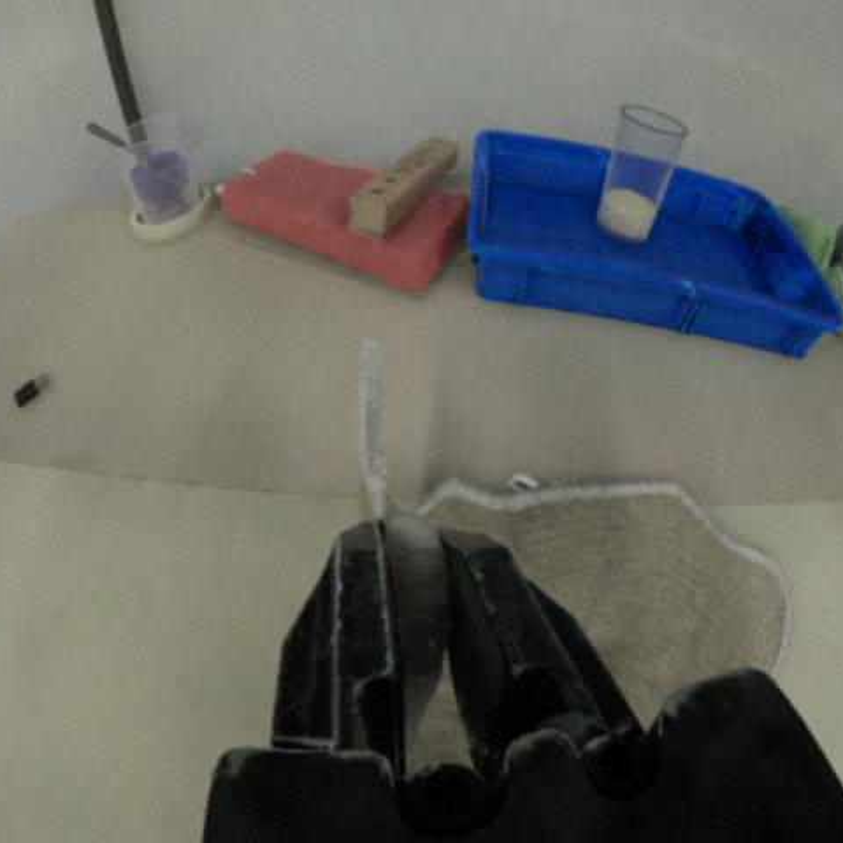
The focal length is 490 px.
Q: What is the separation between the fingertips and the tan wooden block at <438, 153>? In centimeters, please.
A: about 40.5 cm
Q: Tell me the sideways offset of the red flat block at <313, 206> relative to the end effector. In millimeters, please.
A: left 46 mm
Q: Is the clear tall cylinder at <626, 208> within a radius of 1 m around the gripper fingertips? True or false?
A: true
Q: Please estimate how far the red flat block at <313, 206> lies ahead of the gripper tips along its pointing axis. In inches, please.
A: about 14.2 in
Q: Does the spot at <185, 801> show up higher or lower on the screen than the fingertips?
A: lower
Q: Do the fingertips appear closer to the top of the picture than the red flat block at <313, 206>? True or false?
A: false
